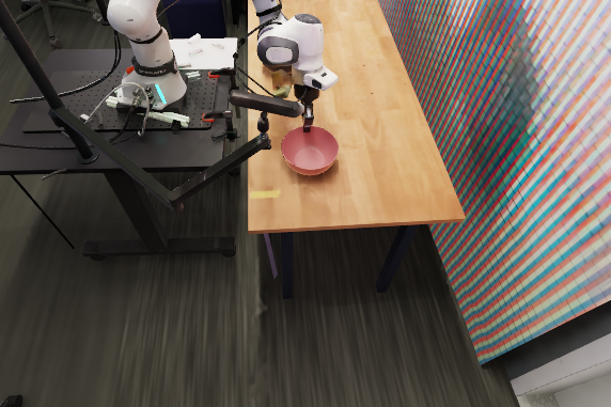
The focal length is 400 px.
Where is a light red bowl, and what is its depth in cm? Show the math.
Position in the image: (319, 150)
Endpoints: (282, 150), (338, 150)
Size in the image = 338 - 282 = 56 px
True size ≈ 16.8 cm
Distance = focal length * true size / size in the image = 400 * 16.8 / 56 = 120.0 cm
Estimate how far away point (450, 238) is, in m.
1.71
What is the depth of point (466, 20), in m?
1.50
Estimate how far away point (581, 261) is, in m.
1.01
